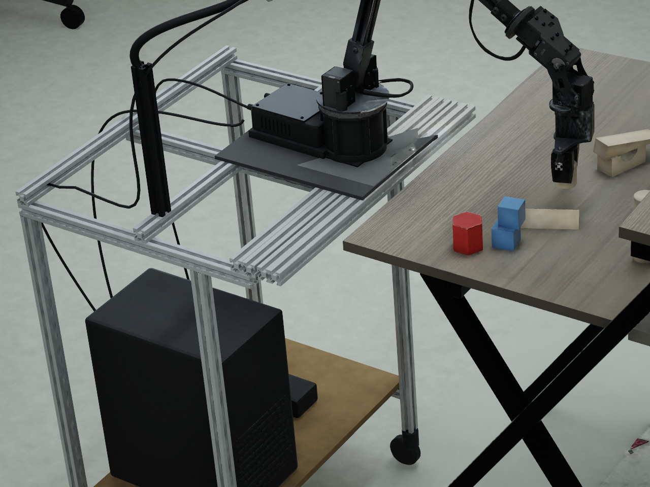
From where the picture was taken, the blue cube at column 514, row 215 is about 2.4 meters away.
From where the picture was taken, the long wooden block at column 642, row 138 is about 2.6 meters away.
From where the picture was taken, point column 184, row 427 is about 2.8 meters away.
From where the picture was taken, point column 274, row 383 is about 2.9 meters away.
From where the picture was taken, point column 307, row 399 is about 3.1 meters away.
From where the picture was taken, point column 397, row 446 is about 3.2 meters away.
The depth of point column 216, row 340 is 2.6 meters.
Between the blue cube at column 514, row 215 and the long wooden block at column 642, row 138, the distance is 0.3 meters.
